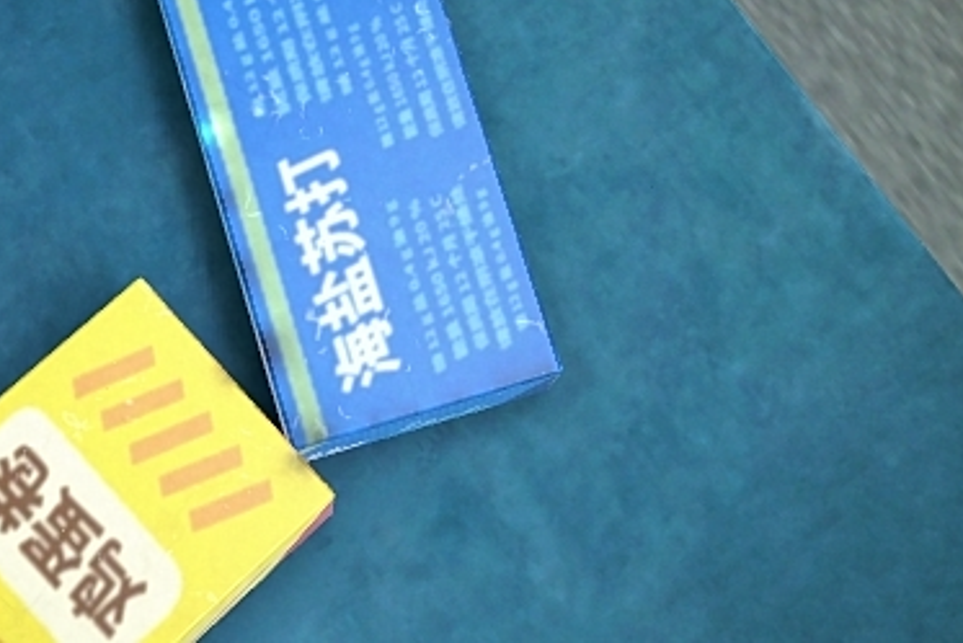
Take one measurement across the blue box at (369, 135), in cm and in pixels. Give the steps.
Real size ≈ 10.1 cm
Opposite edges: (212, 186), (474, 101)
Size in the image = sqrt((474 - 212)^2 + (186 - 101)^2) = 275 px
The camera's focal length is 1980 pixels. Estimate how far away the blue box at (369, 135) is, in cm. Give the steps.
Distance = focal length * real size / size in the image = 1980 * 10.1 / 275 = 72.7 cm
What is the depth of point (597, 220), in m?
0.756
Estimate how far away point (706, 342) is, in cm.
74.2
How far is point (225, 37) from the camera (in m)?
0.737
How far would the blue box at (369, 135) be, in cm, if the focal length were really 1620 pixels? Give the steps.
Distance = focal length * real size / size in the image = 1620 * 10.1 / 275 = 59.5 cm
